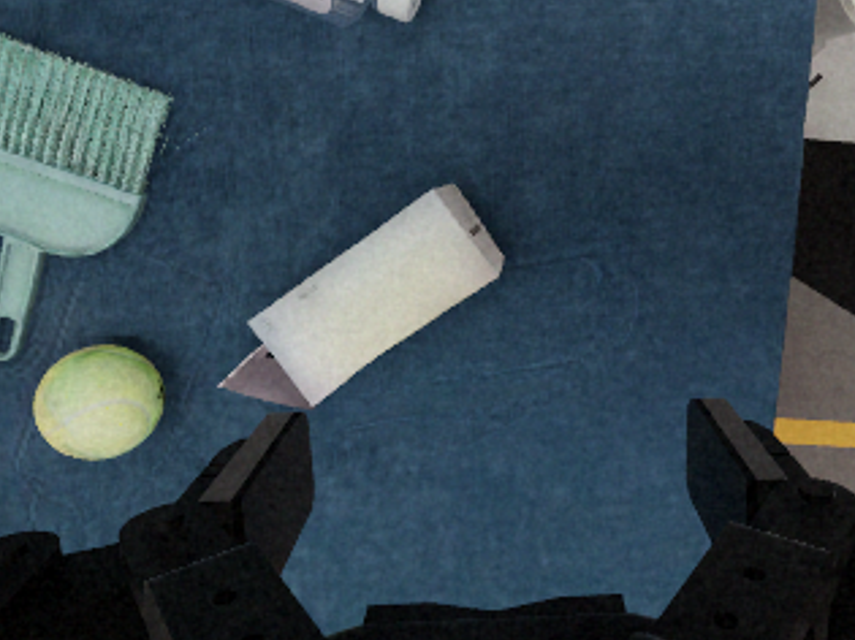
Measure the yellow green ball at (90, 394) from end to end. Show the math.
Actual span ~ 6.6 cm
Opposite edges: (57, 361), (140, 444)
Span in the image = sqrt((140 - 57)**2 + (444 - 361)**2) = 117 px
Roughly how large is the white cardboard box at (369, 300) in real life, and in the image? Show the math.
Actual span ~ 16.6 cm
Opposite edges: (240, 393), (480, 221)
Span in the image = sqrt((480 - 240)**2 + (393 - 221)**2) = 295 px
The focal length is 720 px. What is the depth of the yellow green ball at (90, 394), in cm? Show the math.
Distance = focal length * actual span / span in the image = 720 * 6.6 / 117 = 40.6 cm
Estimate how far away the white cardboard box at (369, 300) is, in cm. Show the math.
Distance = focal length * actual span / span in the image = 720 * 16.6 / 295 = 40.5 cm
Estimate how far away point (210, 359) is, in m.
0.460
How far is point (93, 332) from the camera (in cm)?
45.6
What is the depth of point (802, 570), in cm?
8.2
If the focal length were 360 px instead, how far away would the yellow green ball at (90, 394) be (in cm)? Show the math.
Distance = focal length * actual span / span in the image = 360 * 6.6 / 117 = 20.3 cm
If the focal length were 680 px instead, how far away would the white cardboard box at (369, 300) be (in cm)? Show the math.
Distance = focal length * actual span / span in the image = 680 * 16.6 / 295 = 38.3 cm
